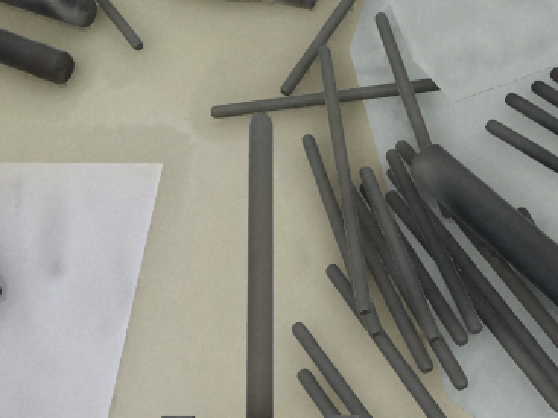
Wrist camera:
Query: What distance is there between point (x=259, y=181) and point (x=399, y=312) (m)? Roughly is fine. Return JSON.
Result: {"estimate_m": 0.10}
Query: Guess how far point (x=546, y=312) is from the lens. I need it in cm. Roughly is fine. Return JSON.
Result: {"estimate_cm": 23}
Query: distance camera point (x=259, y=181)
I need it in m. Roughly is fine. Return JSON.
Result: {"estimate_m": 0.15}
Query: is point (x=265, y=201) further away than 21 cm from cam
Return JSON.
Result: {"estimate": false}
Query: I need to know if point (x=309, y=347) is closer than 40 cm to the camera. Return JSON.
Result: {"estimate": true}
